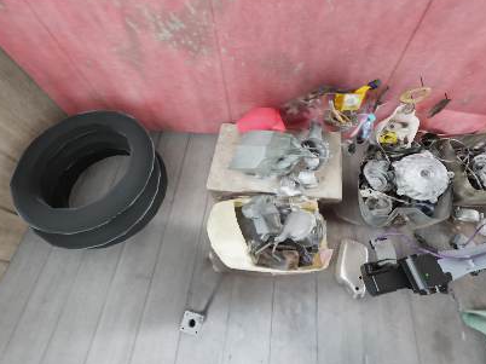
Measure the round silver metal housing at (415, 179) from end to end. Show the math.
Actual span ≈ 17.5 cm
Endpoints: (403, 194), (434, 158)
Span in pixels = sqrt((434 - 403)^2 + (194 - 158)^2) = 48 px
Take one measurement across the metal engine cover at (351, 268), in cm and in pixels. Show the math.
Actual span ≈ 18.8 cm
Endpoints: (349, 292), (354, 240)
Span in pixels = sqrt((354 - 349)^2 + (292 - 240)^2) = 52 px
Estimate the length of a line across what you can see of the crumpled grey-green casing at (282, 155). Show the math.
Actual span ≈ 15.5 cm
Endpoints: (279, 174), (287, 134)
Span in pixels = sqrt((287 - 279)^2 + (174 - 134)^2) = 41 px
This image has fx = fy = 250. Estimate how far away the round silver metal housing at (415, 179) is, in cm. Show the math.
Depth = focal length * actual span / span in pixels = 250 * 17.5 / 48 = 91.1 cm
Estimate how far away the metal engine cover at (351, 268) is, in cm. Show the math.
Depth = focal length * actual span / span in pixels = 250 * 18.8 / 52 = 90.4 cm
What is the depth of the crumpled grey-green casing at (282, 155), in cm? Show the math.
Depth = focal length * actual span / span in pixels = 250 * 15.5 / 41 = 94.5 cm
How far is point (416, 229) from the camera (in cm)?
101.5
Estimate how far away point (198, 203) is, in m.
1.142
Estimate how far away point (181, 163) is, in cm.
124.9
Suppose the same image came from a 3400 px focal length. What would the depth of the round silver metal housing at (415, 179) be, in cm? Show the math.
Depth = focal length * actual span / span in pixels = 3400 * 17.5 / 48 = 1239.6 cm
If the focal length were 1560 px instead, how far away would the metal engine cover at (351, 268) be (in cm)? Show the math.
Depth = focal length * actual span / span in pixels = 1560 * 18.8 / 52 = 564.0 cm
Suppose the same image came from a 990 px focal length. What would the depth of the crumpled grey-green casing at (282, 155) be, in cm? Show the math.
Depth = focal length * actual span / span in pixels = 990 * 15.5 / 41 = 374.3 cm
